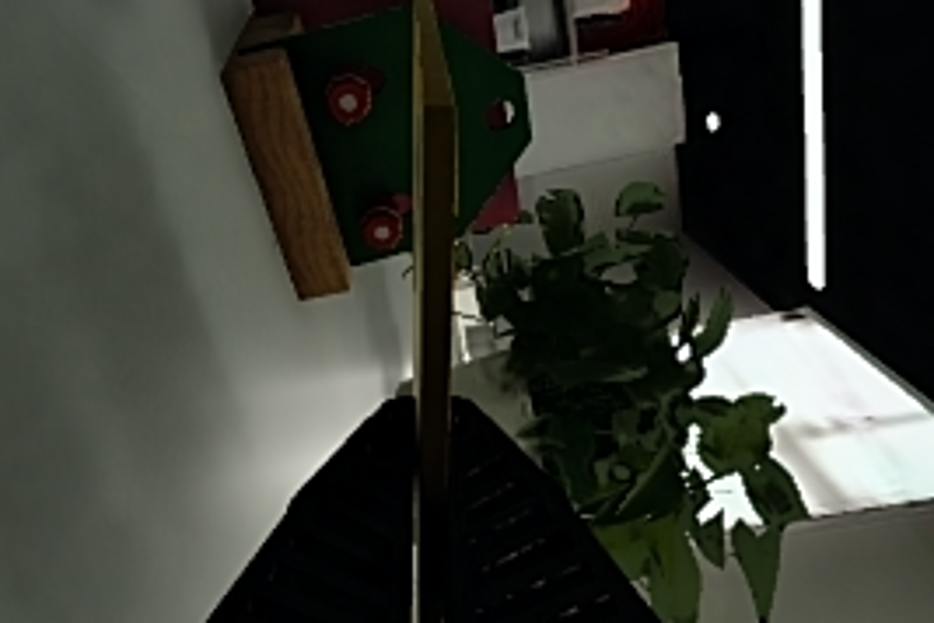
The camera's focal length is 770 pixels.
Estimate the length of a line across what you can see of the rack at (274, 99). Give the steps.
Real size ≈ 16.4 cm
Edges: (253, 10), (311, 296)
Apparent size = √((311 − 253)² + (296 − 10)²) = 292 px
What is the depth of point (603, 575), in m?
0.098
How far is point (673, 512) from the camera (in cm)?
71.4
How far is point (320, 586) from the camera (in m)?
0.098
